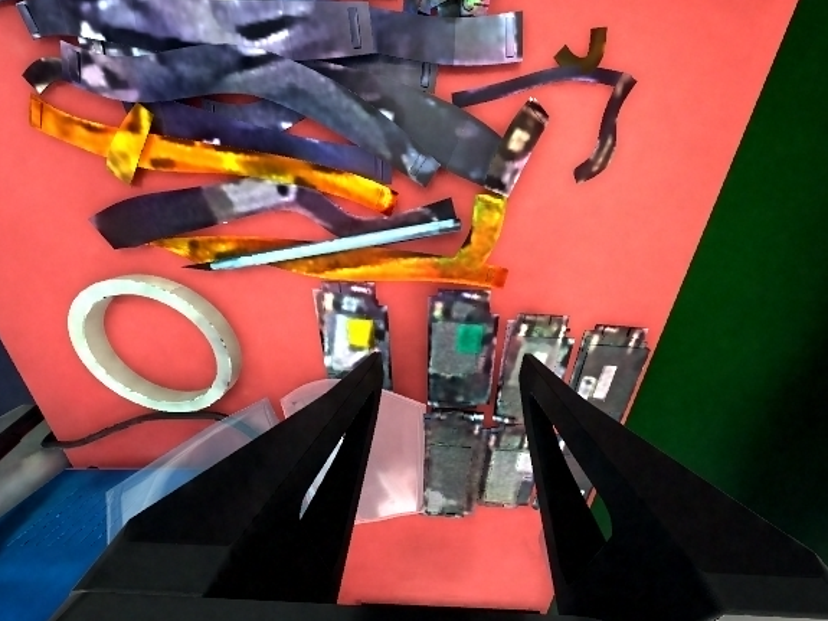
Tool tip moves 5 cm along its heading. Still short of the grey strip at pixel (350, 35) afterwards? (Y/N)

Y

The orange strip at pixel (131, 147): how far in front of the fingers, along the direction the hand points? Measure in cm.

About 7.6 cm

I need to line up with the orange strip at pixel (131, 147). How far sideways? Measure in cm.

Left by 16.5 cm

